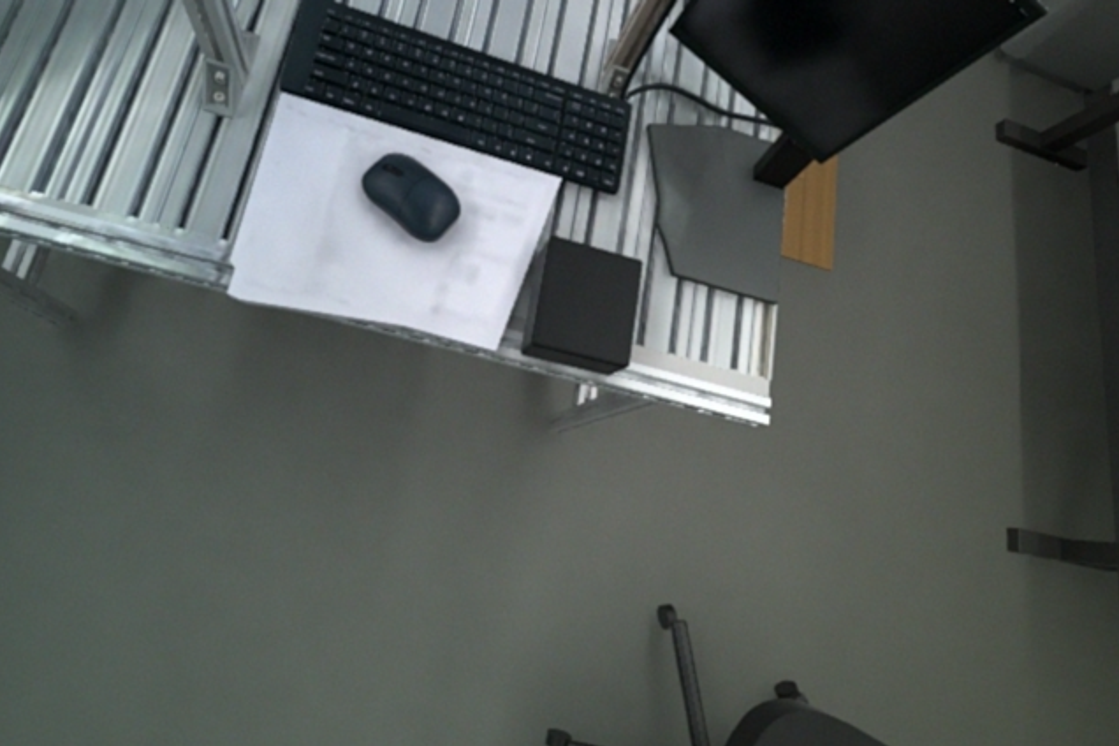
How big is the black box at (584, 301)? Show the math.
Physical size ≈ 12.6 cm
Opposite edges: (573, 367), (595, 246)
Apparent size = sqrt((595 - 573)^2 + (367 - 246)^2) = 123 px
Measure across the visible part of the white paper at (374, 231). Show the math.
Physical size ≈ 27.8 cm
Opposite edges: (250, 193), (523, 277)
Apparent size = sqrt((523 - 250)^2 + (277 - 193)^2) = 286 px
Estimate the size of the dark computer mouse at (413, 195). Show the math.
Physical size ≈ 10.0 cm
Opposite edges: (375, 162), (450, 228)
Apparent size = sqrt((450 - 375)^2 + (228 - 162)^2) = 100 px
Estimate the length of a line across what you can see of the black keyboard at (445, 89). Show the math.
Physical size ≈ 37.3 cm
Opposite edges: (292, 41), (626, 146)
Apparent size = sqrt((626 - 292)^2 + (146 - 41)^2) = 350 px
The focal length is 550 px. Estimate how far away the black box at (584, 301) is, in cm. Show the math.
Distance from the camera = focal length * physical size / apparent size = 550 * 12.6 / 123 = 56.3 cm
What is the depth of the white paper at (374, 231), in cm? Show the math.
Distance from the camera = focal length * physical size / apparent size = 550 * 27.8 / 286 = 53.5 cm
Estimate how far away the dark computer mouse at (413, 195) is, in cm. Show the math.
Distance from the camera = focal length * physical size / apparent size = 550 * 10.0 / 100 = 55.0 cm
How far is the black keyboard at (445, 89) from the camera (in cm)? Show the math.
Distance from the camera = focal length * physical size / apparent size = 550 * 37.3 / 350 = 58.6 cm
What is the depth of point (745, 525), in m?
1.436
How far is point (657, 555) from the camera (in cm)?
136.5
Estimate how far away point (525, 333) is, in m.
0.572
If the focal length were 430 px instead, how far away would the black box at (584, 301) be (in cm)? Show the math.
Distance from the camera = focal length * physical size / apparent size = 430 * 12.6 / 123 = 44.0 cm
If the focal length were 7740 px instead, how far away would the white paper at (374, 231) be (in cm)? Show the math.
Distance from the camera = focal length * physical size / apparent size = 7740 * 27.8 / 286 = 752.3 cm
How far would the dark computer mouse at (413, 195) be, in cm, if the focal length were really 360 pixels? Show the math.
Distance from the camera = focal length * physical size / apparent size = 360 * 10.0 / 100 = 36.0 cm
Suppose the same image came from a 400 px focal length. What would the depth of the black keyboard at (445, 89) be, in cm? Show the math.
Distance from the camera = focal length * physical size / apparent size = 400 * 37.3 / 350 = 42.6 cm
